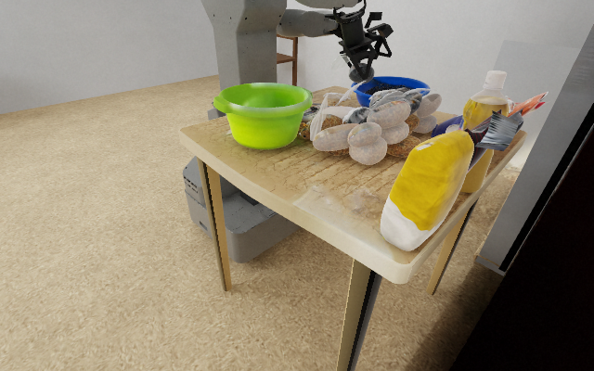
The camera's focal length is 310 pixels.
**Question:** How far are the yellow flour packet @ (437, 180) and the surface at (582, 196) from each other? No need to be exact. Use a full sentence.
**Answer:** Taking depth into account, the yellow flour packet @ (437, 180) and the surface at (582, 196) are 30 centimeters apart.

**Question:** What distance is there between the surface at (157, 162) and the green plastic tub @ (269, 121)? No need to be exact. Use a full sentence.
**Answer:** The 3D distance between the surface at (157, 162) and the green plastic tub @ (269, 121) comes to 179 centimeters.

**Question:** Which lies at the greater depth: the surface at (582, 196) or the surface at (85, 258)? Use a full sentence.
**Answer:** Ranking the surface at (582, 196) and the surface at (85, 258) by depth, the farther comes out as the surface at (85, 258).

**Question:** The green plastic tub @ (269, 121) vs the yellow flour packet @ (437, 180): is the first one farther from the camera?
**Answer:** yes

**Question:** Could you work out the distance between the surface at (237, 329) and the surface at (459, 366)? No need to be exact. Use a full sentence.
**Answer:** The distance from the surface at (237, 329) to the surface at (459, 366) is 78 centimeters.

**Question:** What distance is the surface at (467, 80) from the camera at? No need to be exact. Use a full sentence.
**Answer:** The surface at (467, 80) appears at a camera distance of 233 centimeters.

